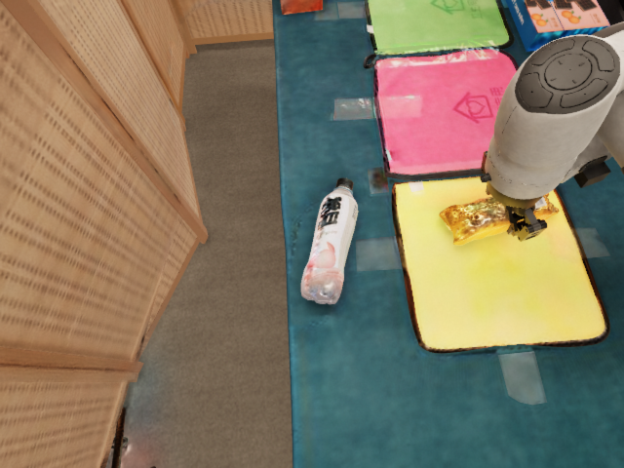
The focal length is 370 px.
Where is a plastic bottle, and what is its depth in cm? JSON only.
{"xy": [321, 276], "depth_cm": 53.4}
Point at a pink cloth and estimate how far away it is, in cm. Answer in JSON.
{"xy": [444, 134], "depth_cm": 69.7}
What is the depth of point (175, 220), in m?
1.16
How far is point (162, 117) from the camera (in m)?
1.23
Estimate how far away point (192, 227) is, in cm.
128.0
